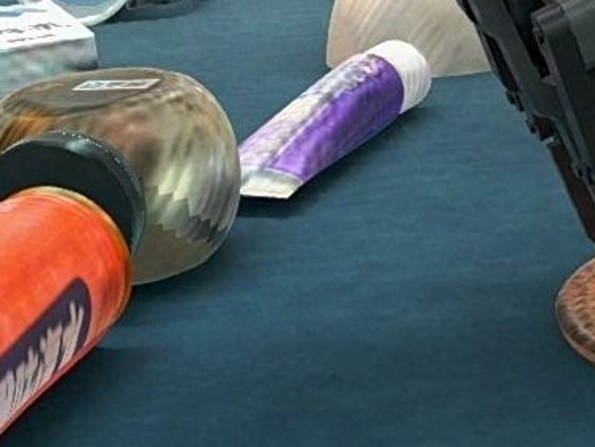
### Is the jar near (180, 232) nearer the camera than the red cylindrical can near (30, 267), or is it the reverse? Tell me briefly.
I'd say the red cylindrical can.

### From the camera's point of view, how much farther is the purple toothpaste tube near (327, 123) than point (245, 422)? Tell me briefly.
The purple toothpaste tube near (327, 123) is 24.3 centimeters farther back.

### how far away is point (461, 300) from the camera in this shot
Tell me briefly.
Maybe 66.5 centimeters.

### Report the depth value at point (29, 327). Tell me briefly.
Point (29, 327) sits about 57.2 centimeters away.

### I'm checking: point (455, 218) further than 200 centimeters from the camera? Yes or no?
No

